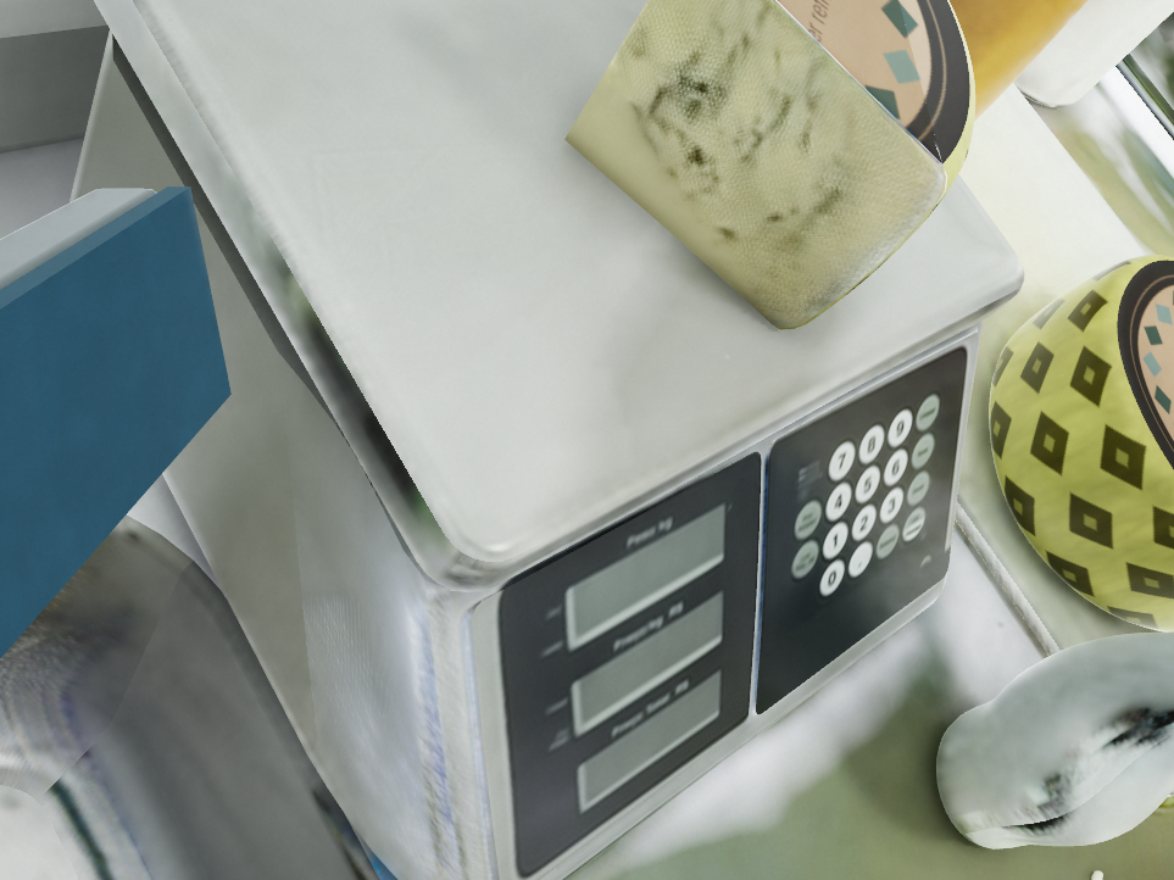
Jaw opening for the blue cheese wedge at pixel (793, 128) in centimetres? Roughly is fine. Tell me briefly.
Close to 10 cm.
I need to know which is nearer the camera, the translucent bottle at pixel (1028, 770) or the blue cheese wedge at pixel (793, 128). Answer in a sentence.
The blue cheese wedge is closer to the camera.
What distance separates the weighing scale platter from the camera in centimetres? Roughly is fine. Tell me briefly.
About 32 cm from the camera.
